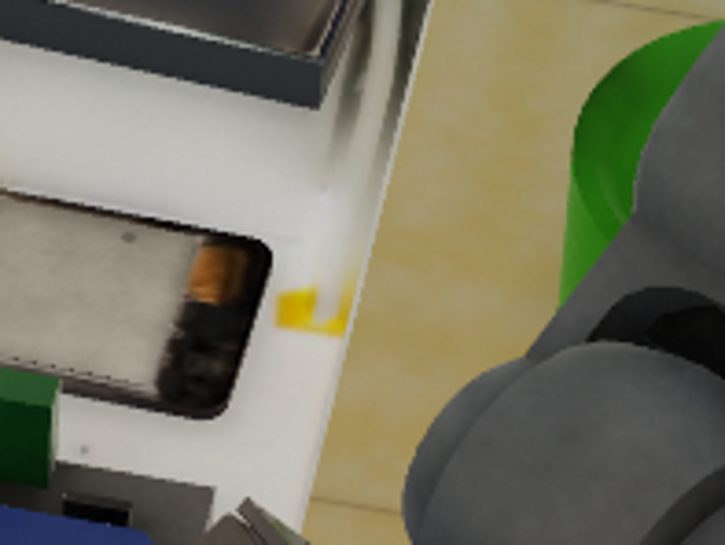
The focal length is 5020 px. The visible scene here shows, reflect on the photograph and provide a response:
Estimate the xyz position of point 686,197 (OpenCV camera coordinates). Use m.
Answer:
(0.076, -0.018, 1.188)

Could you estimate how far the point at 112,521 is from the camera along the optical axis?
135.8cm

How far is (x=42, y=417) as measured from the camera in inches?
53.80

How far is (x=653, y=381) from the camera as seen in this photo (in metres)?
1.166

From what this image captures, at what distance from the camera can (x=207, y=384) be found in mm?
1440

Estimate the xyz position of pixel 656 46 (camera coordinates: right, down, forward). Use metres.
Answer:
(0.146, -0.112, 2.499)

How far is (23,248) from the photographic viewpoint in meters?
1.474

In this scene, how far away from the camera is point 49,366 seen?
1.441 meters

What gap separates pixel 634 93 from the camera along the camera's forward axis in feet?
8.135

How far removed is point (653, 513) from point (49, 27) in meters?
0.451

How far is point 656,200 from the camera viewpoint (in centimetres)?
119.6

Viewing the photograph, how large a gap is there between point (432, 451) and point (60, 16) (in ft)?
1.271

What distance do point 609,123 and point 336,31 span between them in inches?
36.68

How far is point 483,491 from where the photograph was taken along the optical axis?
1158 millimetres

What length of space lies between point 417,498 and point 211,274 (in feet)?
0.967

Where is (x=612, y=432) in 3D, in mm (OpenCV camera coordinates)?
(57, 37, 1152)

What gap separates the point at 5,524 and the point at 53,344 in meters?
0.106
